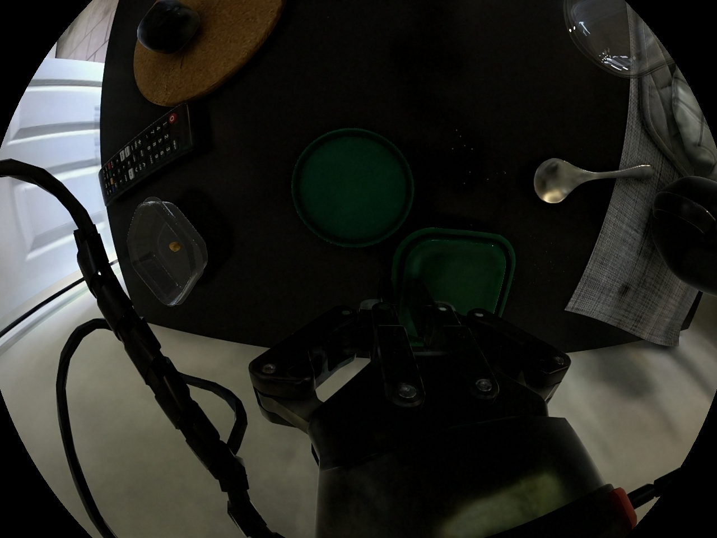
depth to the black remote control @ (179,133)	157 millimeters.
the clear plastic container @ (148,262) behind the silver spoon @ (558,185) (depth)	63 millimeters.
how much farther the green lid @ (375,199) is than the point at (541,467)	153 millimeters.
